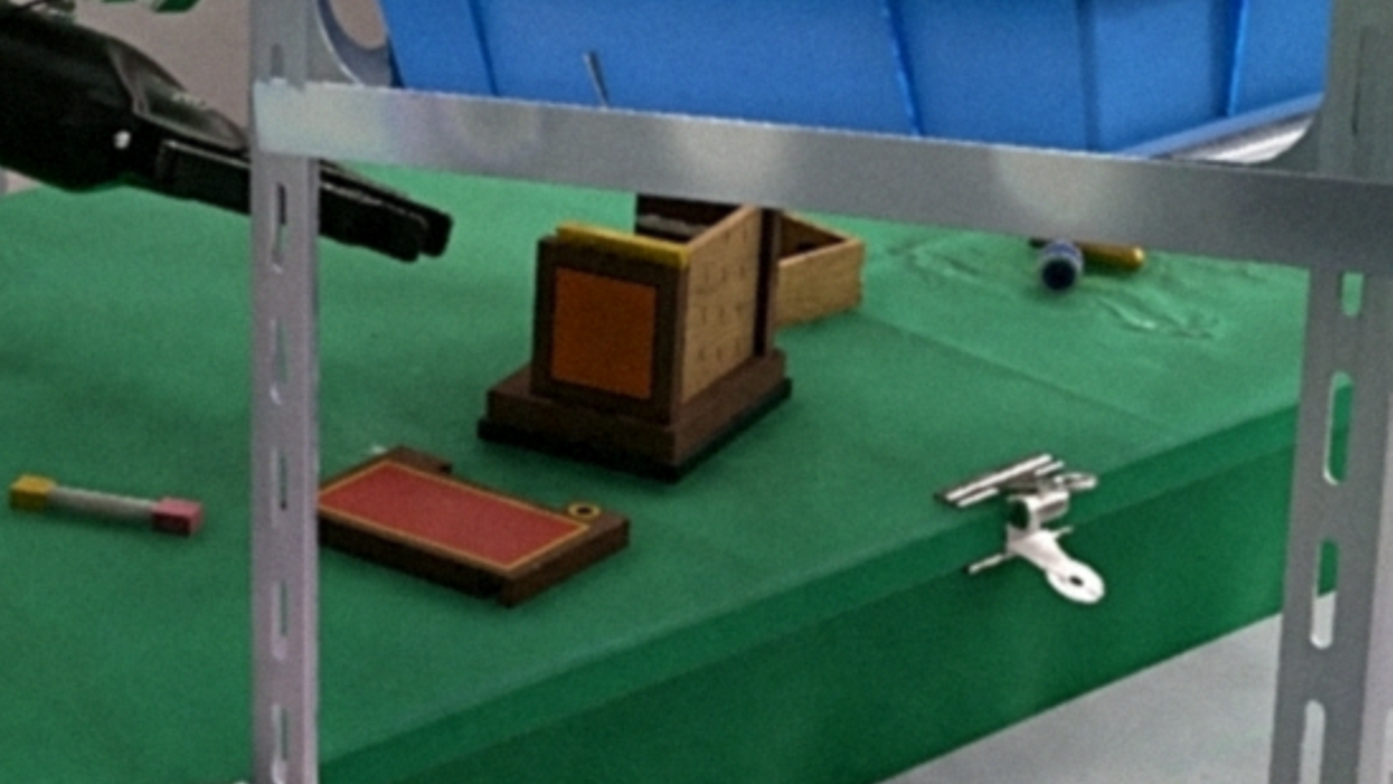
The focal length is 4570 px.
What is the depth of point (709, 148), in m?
1.477
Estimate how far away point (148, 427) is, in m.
2.076
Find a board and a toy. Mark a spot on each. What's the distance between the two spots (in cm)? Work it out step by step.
Board: pixel (376, 503), depth ~ 196.7 cm
Toy: pixel (173, 513), depth ~ 195.8 cm
Gap across the image ~ 8.7 cm
Depth gap = 196.7 - 195.8 = 0.9 cm
Straight-line distance = sqrt(gap across the image**2 + depth gap**2) = sqrt(8.7**2 + 0.9**2) = 8.7 cm
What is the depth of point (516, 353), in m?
2.180
